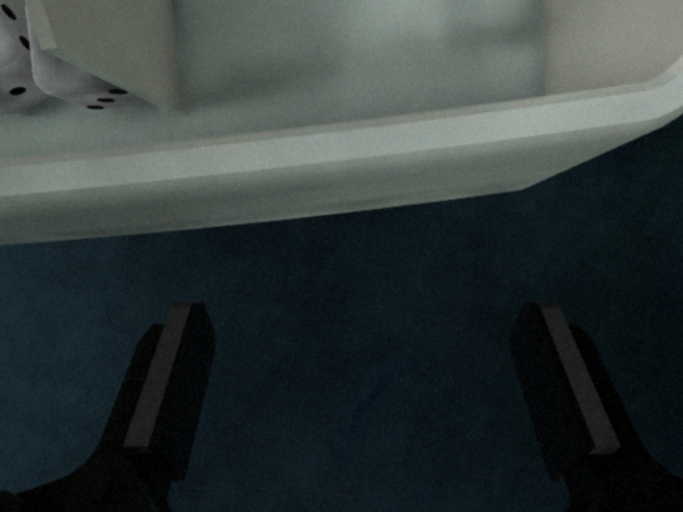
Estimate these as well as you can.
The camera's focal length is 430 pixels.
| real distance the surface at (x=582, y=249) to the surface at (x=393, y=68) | 24 centimetres. |
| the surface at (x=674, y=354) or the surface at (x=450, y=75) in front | The surface at (x=450, y=75). |
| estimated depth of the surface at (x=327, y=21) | 7 centimetres. |
